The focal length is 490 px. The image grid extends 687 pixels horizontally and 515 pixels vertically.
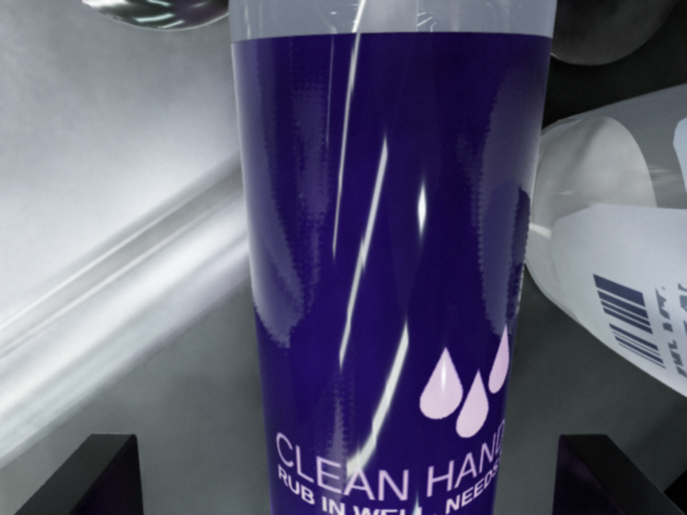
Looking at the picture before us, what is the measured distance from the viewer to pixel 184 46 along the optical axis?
9.0 centimetres

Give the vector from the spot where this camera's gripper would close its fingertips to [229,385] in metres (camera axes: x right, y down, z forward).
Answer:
(-0.028, -0.007, 0.026)

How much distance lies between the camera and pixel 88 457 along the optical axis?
72 mm

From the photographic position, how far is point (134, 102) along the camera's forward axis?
90 millimetres

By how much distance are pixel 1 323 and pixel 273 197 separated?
6.3cm

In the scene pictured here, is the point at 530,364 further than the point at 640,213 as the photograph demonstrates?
Yes

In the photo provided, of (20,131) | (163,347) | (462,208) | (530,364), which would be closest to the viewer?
(462,208)

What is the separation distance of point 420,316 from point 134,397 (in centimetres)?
7.4

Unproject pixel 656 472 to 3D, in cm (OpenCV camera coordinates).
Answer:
(12.7, 8.7, 19.8)

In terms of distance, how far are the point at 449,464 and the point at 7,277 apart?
0.278 ft

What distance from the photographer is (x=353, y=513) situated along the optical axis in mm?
79

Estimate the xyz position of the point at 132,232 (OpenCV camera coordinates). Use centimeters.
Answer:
(-4.1, -0.5, 9.6)

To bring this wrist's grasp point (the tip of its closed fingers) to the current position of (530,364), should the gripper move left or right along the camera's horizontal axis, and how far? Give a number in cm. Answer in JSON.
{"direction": "right", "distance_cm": 5.7}

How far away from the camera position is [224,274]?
0.104 meters

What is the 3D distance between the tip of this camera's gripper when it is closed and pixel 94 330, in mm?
55

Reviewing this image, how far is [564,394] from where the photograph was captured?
16.2 cm

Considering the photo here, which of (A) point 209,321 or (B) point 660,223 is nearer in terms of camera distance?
(B) point 660,223

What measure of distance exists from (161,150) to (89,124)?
0.013 m

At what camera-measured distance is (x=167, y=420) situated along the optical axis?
112 mm

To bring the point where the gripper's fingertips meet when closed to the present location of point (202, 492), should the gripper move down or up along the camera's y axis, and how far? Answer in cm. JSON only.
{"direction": "down", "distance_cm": 2.1}

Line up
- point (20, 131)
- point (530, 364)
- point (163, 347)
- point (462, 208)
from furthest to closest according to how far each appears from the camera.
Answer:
point (530, 364) > point (163, 347) > point (20, 131) > point (462, 208)

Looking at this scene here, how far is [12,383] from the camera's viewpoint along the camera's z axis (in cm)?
9.3

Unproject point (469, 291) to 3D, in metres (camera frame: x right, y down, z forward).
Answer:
(0.017, 0.005, 0.066)

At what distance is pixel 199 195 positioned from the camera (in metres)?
0.098

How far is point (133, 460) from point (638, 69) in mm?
155

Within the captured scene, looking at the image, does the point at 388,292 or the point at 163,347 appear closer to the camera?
the point at 388,292

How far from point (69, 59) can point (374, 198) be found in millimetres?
63
